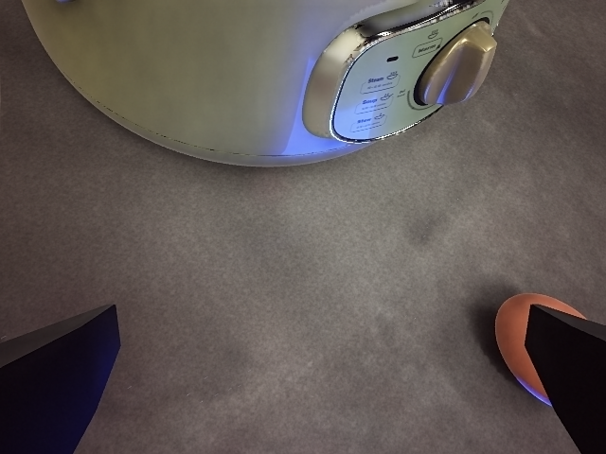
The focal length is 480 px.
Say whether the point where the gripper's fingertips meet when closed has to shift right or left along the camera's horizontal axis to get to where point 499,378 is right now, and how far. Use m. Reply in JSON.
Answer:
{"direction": "right", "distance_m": 0.095}

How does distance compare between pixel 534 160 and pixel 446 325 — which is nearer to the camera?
pixel 446 325

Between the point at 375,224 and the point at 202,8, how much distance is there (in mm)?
149

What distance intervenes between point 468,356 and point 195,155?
0.171 m

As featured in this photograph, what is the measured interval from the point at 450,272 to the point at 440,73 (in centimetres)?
11.2

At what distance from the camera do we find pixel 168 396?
0.216 m

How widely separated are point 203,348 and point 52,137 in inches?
5.52

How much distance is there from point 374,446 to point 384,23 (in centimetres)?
18.0

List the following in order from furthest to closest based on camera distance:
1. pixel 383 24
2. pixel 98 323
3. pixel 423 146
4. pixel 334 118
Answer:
pixel 423 146 > pixel 334 118 > pixel 383 24 > pixel 98 323

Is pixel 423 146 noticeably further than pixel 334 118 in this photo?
Yes

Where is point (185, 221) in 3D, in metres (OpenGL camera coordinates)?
(-0.061, 0.003, -0.250)

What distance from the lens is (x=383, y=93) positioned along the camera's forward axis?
0.194 metres

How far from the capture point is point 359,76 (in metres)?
0.180

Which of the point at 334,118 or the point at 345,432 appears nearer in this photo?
the point at 334,118

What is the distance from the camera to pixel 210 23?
162 mm

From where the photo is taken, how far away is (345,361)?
23.4 cm

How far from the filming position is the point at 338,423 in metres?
0.222

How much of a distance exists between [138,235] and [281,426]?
0.116m

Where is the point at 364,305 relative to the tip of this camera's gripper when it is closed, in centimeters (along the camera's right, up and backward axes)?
(2.7, -1.7, -14.2)

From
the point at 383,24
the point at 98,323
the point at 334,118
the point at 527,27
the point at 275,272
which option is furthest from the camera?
the point at 527,27

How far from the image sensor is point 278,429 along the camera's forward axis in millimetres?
218

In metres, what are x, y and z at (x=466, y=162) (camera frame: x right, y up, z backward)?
(0.099, 0.039, -0.292)

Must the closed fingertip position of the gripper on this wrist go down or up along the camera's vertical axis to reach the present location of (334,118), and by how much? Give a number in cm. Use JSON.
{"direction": "up", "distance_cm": 6.7}

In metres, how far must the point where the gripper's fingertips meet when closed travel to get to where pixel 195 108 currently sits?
0.130

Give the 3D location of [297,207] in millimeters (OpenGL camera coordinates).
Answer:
(-3, 11, -263)

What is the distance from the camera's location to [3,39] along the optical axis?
0.277 meters

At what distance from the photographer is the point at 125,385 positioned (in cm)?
21.5
